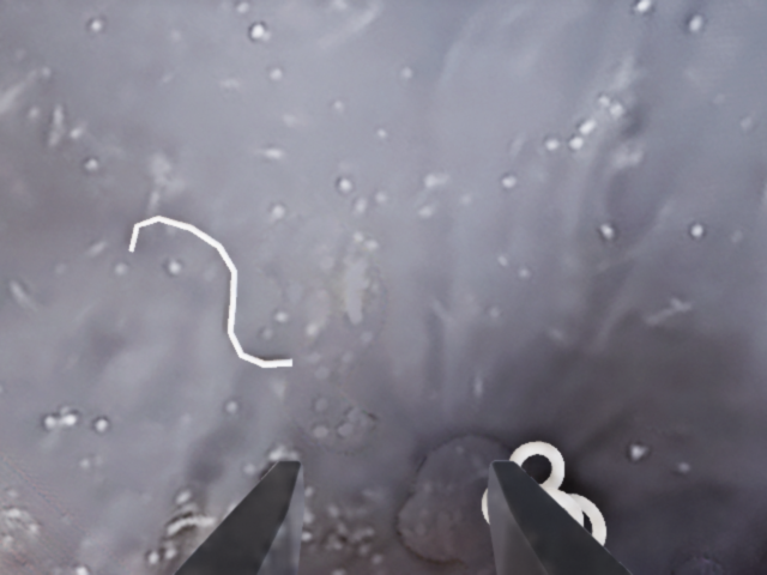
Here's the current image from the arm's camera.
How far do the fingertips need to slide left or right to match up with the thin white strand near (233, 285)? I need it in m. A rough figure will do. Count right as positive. -0.04
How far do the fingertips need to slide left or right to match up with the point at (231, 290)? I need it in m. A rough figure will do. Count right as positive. -0.04
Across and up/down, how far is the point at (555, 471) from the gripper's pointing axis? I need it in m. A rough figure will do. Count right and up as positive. 0.05, -0.04
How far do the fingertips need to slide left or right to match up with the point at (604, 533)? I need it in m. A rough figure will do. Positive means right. 0.06
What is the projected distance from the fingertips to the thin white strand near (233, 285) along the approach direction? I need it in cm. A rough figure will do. 7
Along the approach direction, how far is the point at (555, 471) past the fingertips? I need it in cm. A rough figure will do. 5
